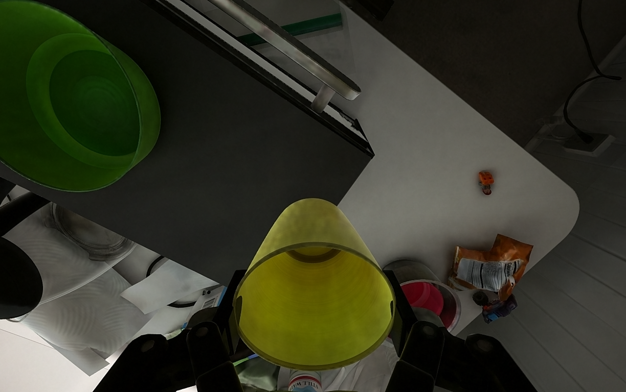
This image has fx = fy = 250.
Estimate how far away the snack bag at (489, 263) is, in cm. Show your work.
True size: about 10.4 cm
Endpoints: (483, 289), (497, 233)
Apparent size = sqrt((497 - 483)^2 + (289 - 233)^2) = 58 px
Depth = focal length * true size / apparent size = 250 * 10.4 / 58 = 44.8 cm
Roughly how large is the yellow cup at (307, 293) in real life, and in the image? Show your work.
True size: about 7.8 cm
Endpoints: (241, 338), (370, 252)
Apparent size = sqrt((370 - 241)^2 + (338 - 252)^2) = 155 px
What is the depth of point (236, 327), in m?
0.12
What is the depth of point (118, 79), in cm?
20.2
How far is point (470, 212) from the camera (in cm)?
46.9
